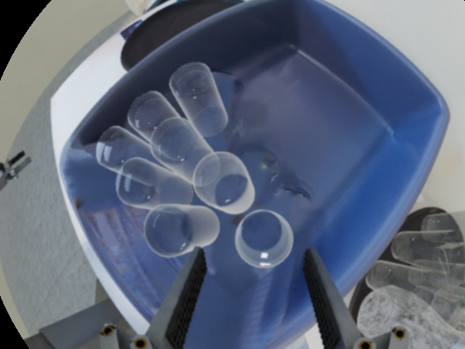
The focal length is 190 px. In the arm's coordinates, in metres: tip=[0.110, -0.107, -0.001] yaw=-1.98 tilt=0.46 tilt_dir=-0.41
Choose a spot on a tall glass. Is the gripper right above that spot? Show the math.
Tall glass: pixel (400, 288)
Where the gripper would land: (255, 249)
Error right in the image ≈ 0.185 m
Error up in the image ≈ -0.072 m
Image right, in the arm's axes = (cos(yaw), sin(yaw)) = (cos(-1.98), sin(-1.98)) = (-0.398, -0.917)
Image up, in the arm's axes = (-sin(yaw), cos(yaw)) = (0.917, -0.398)
Move = error right * image right + error up * image up = 0.185 * (-0.398, -0.917) + (-0.072) * (0.917, -0.398) = (-0.140, -0.141) m
New position = tip + move = (0.110, -0.107) + (-0.140, -0.141) = (-0.030, -0.248) m
Distance to move = sqrt((-0.140)^2 + (-0.141)^2) = 0.199 m
Lined up (within 0.02 m)? 0.199 >= 0.02, so no
